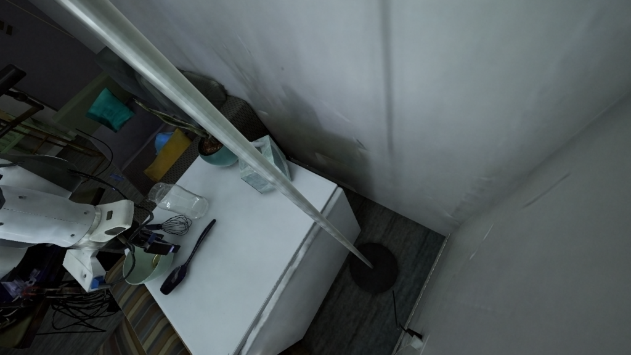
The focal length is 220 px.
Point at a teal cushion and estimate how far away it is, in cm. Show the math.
Position in the image: (115, 111)
Edges: (99, 123), (120, 100)
Apparent size = sqrt((120 - 99)^2 + (123 - 100)^2) = 31 px
Actual size: about 22.6 cm
Depth = focal length * actual size / apparent size = 220 * 22.6 / 31 = 160.4 cm
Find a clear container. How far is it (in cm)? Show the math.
Position in the image: (187, 201)
Edges: (174, 212), (183, 188)
Apparent size = sqrt((183 - 174)^2 + (212 - 188)^2) = 26 px
Actual size: about 8.3 cm
Depth = focal length * actual size / apparent size = 220 * 8.3 / 26 = 70.2 cm
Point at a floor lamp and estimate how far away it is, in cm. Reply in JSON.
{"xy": [137, 52], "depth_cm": 10.7}
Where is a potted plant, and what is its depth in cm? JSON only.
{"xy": [219, 150], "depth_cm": 73.5}
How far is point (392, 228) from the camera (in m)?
1.207
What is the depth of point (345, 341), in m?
1.048
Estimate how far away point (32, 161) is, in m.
0.422
